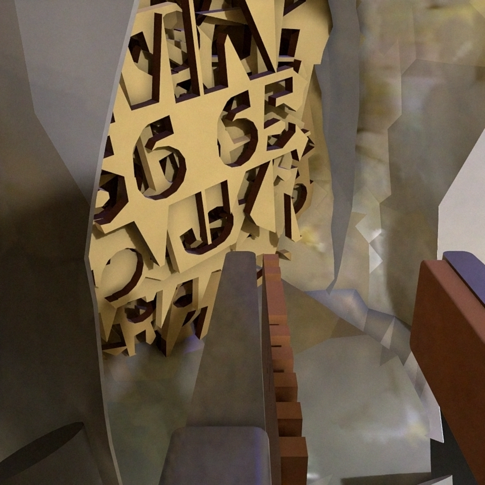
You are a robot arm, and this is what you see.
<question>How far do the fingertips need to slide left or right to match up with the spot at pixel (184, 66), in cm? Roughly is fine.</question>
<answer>My estimate is 3 cm to the left.</answer>
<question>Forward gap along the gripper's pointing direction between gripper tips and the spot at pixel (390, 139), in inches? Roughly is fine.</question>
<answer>Around 5 in to go.</answer>
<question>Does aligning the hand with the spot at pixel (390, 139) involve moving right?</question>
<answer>Yes.</answer>
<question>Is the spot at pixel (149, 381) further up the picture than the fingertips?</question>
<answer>No.</answer>
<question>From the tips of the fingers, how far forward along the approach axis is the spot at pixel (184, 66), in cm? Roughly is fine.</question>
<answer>Around 7 cm to go.</answer>
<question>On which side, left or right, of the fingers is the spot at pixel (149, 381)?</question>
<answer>Left, I think.</answer>
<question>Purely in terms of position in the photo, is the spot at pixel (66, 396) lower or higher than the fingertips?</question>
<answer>The spot at pixel (66, 396) is lower in the photo.</answer>
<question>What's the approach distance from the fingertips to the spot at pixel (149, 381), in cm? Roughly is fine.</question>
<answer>The spot at pixel (149, 381): 8 cm.</answer>
